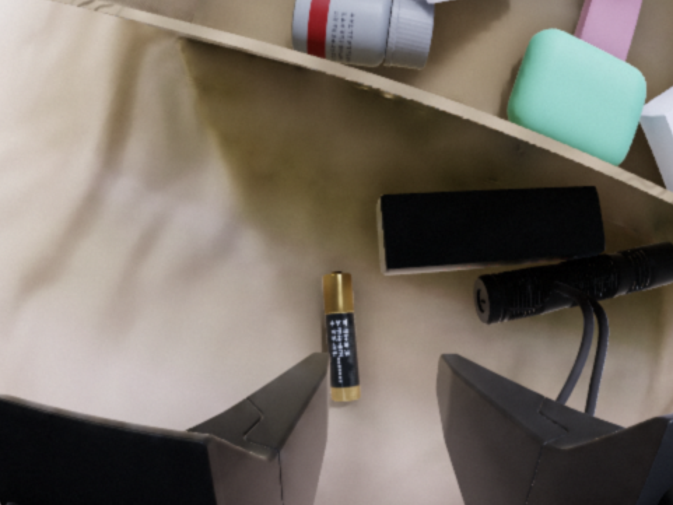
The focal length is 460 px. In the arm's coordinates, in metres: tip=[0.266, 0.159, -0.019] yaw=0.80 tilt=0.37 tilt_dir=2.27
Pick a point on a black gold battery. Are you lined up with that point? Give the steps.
Black gold battery: at (343, 316)
Spot straight below the gripper: (366, 354)
Offset right in the picture ≈ -0.008 m
Offset up in the picture ≈ 0.014 m
Picture right, in the arm's axes = (cos(yaw), sin(yaw)) = (cos(0.80), sin(0.80)) = (0.697, 0.717)
Picture up, in the arm's axes = (-sin(yaw), cos(yaw)) = (-0.717, 0.697)
Move = offset right * picture right + offset up * picture up = -0.008 * (0.697, 0.717) + 0.014 * (-0.717, 0.697) = (-0.016, 0.004) m
Target = tip + move = (0.266, 0.159) + (-0.016, 0.004) = (0.250, 0.163) m
Distance to move = sqrt((-0.016)^2 + 0.004^2) = 0.016 m
Lined up (within 0.02 m)? 0.016 < 0.02, so yes
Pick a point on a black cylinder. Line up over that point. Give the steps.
Black cylinder: at (570, 279)
Spot straight below the gripper: (366, 354)
Offset right in the picture ≈ 0.072 m
Offset up in the picture ≈ 0.027 m
Picture right, in the arm's axes = (cos(yaw), sin(yaw)) = (cos(0.80), sin(0.80)) = (0.697, 0.717)
Picture up, in the arm's axes = (-sin(yaw), cos(yaw)) = (-0.717, 0.697)
Move = offset right * picture right + offset up * picture up = 0.072 * (0.697, 0.717) + 0.027 * (-0.717, 0.697) = (0.031, 0.070) m
Target = tip + move = (0.266, 0.159) + (0.031, 0.070) = (0.297, 0.229) m
Distance to move = sqrt(0.031^2 + 0.070^2) = 0.077 m
Already lined up (within 0.02 m)? 0.077 >= 0.02, so no
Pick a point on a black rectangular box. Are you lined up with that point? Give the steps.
Black rectangular box: at (402, 220)
Spot straight below the gripper: (366, 354)
Offset right in the picture ≈ 0.010 m
Offset up in the picture ≈ 0.046 m
Picture right, in the arm's axes = (cos(yaw), sin(yaw)) = (cos(0.80), sin(0.80)) = (0.697, 0.717)
Picture up, in the arm's axes = (-sin(yaw), cos(yaw)) = (-0.717, 0.697)
Move = offset right * picture right + offset up * picture up = 0.010 * (0.697, 0.717) + 0.046 * (-0.717, 0.697) = (-0.026, 0.039) m
Target = tip + move = (0.266, 0.159) + (-0.026, 0.039) = (0.240, 0.198) m
Distance to move = sqrt((-0.026)^2 + 0.039^2) = 0.047 m
Lined up (within 0.02 m)? 0.047 >= 0.02, so no
